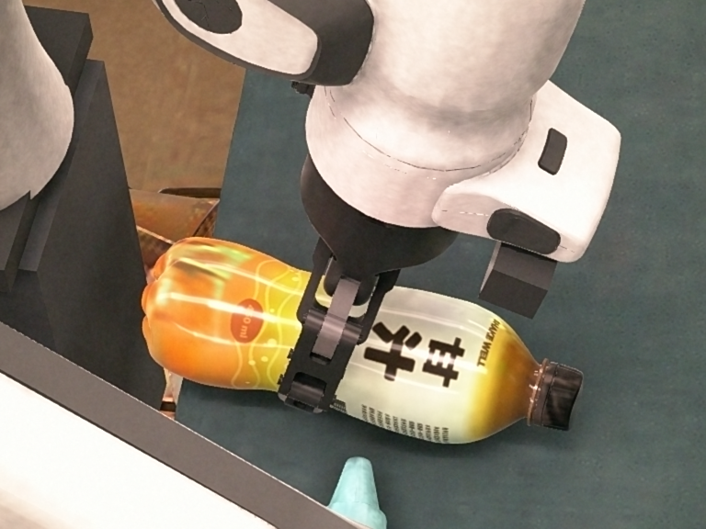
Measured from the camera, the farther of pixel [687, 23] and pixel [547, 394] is pixel [687, 23].
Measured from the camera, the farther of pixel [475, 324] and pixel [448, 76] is pixel [475, 324].
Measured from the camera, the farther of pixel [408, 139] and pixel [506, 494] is pixel [506, 494].
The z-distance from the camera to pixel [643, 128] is one hundred thirty-six centimetres.
